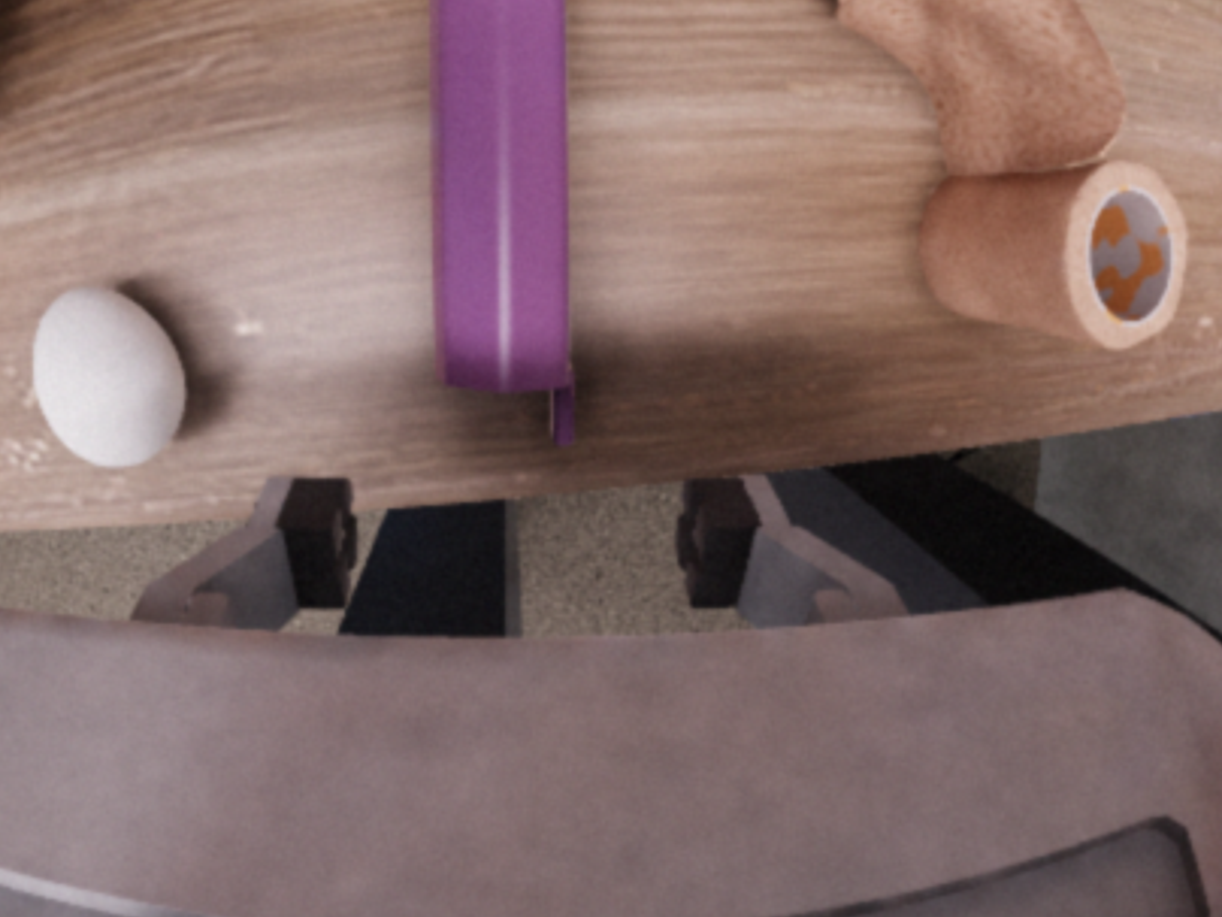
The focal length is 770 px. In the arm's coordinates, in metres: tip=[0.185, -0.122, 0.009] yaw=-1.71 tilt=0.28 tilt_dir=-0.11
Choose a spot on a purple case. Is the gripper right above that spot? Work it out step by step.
Purple case: at (524, 164)
Spot straight below the gripper: (513, 394)
Offset right in the picture ≈ 0.003 m
Offset up in the picture ≈ 0.066 m
Picture right, in the arm's axes = (cos(yaw), sin(yaw)) = (cos(-1.71), sin(-1.71)) = (-0.139, -0.990)
Picture up, in the arm's axes = (-sin(yaw), cos(yaw)) = (0.990, -0.139)
Move = offset right · picture right + offset up · picture up = 0.003 · (-0.139, -0.990) + 0.066 · (0.990, -0.139) = (0.065, -0.012) m
New position = tip + move = (0.185, -0.122) + (0.065, -0.012) = (0.250, -0.134) m
Distance to move = √(0.065² + (-0.012)²) = 0.066 m
Lined up (within 0.02 m)? 0.066 ≥ 0.02, so no
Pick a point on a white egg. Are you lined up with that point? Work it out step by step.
White egg: at (104, 407)
Spot straight below the gripper: (513, 394)
Offset right in the picture ≈ -0.110 m
Offset up in the picture ≈ 0.007 m
Picture right, in the arm's axes = (cos(yaw), sin(yaw)) = (cos(-1.71), sin(-1.71)) = (-0.139, -0.990)
Picture up, in the arm's axes = (-sin(yaw), cos(yaw)) = (0.990, -0.139)
Move = offset right · picture right + offset up · picture up = -0.110 · (-0.139, -0.990) + 0.007 · (0.990, -0.139) = (0.022, 0.108) m
New position = tip + move = (0.185, -0.122) + (0.022, 0.108) = (0.207, -0.014) m
Distance to move = √(0.022² + 0.108²) = 0.110 m
Lined up (within 0.02 m)? 0.110 ≥ 0.02, so no
